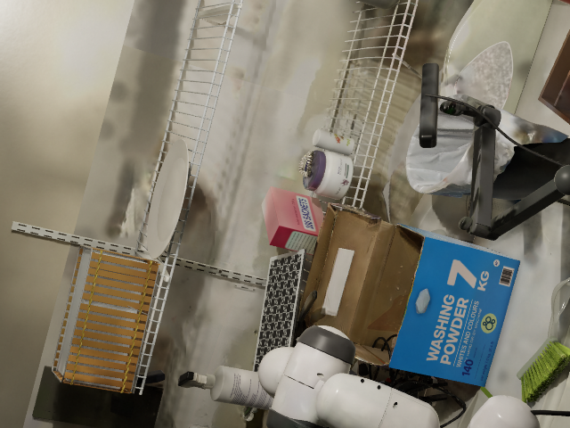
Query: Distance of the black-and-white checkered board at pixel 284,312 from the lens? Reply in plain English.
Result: About 2.40 m.
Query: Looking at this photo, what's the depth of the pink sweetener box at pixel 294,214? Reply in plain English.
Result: That's 2.42 m.
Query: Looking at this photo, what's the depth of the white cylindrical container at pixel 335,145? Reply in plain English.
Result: Roughly 2.37 m from the viewpoint.
